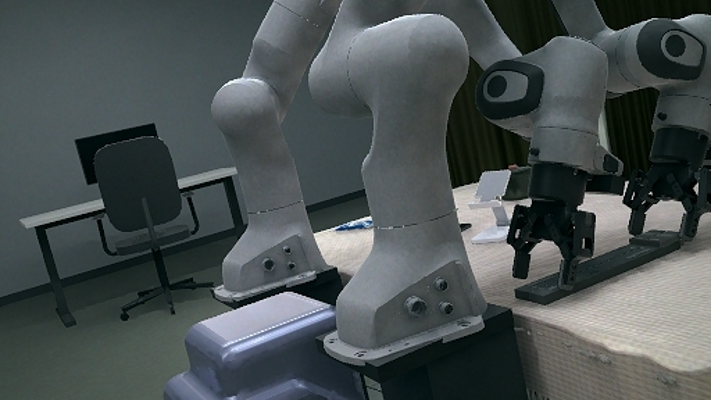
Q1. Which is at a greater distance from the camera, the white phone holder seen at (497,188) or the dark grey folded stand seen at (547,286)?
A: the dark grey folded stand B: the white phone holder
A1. B

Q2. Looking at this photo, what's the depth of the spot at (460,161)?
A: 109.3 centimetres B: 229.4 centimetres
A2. B

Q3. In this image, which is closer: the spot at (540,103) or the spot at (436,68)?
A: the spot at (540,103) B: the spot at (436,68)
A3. B

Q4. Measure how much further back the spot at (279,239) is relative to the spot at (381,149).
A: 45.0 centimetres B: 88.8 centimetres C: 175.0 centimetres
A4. A

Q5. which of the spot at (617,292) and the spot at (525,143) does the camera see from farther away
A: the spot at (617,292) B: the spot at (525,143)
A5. B

